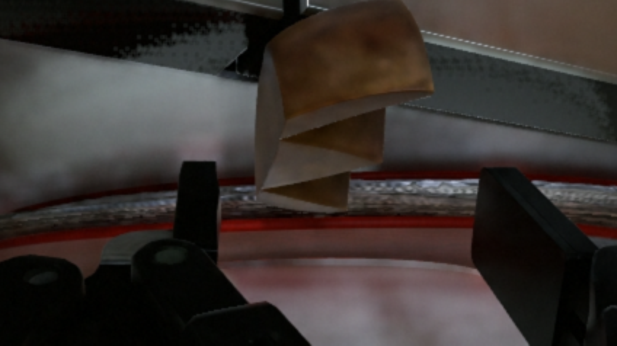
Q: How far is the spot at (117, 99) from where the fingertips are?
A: approx. 60 millimetres
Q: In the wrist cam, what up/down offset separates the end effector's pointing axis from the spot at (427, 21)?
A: up: 37 millimetres
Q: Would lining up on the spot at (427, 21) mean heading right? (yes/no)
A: yes
